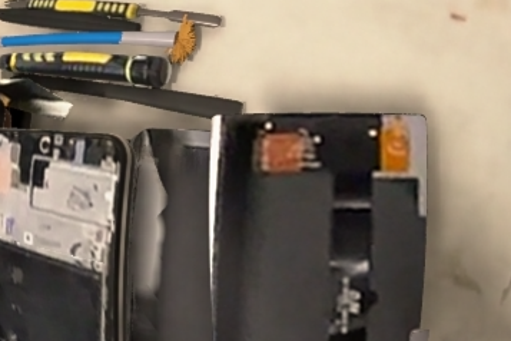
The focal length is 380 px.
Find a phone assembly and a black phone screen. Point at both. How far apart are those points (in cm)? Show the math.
Phone assembly: at (26, 285), depth ≈ 12.6 cm
Black phone screen: at (354, 281), depth ≈ 11.0 cm
Gap in the image plane ≈ 12.5 cm
Depth gap = 12.6 - 11.0 = 1.6 cm
Total distance = sqrt(gap in the image plane^2 + depth gap^2) = sqrt(12.5^2 + 1.6^2) = 12.6 cm
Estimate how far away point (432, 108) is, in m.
0.15
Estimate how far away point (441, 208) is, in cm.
14.9
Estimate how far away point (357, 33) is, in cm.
15.0
